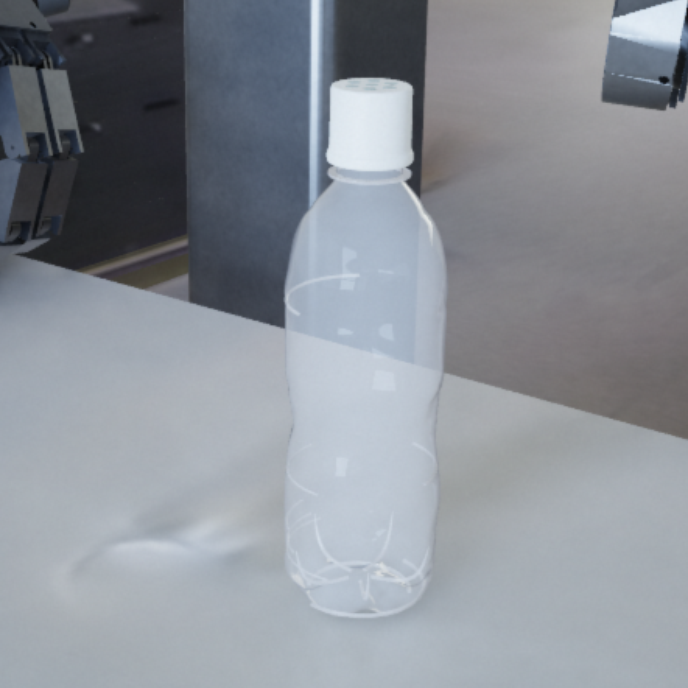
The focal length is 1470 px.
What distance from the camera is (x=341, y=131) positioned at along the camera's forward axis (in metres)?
0.538

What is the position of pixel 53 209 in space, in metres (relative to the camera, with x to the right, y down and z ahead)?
(-0.186, -0.086, 0.939)

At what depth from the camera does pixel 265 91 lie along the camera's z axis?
3.477 ft

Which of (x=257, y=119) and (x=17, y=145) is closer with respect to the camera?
(x=17, y=145)

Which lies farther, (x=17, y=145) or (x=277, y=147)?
(x=277, y=147)

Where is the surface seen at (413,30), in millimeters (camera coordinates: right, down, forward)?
(52, -235, 1101)

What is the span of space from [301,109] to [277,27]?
0.060m

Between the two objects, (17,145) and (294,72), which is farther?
(294,72)

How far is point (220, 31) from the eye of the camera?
3.508ft

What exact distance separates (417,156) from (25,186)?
1.163 feet

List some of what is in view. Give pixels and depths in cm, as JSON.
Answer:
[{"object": "clear water bottle", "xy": [335, 466], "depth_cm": 56.8}]

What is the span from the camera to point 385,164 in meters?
0.538

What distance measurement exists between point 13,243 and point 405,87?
0.450 m

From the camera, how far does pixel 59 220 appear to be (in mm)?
950

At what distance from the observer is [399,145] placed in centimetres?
54.0

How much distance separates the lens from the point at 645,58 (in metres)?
0.693

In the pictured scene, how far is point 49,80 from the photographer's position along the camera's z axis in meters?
0.921

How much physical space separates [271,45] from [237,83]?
0.044m
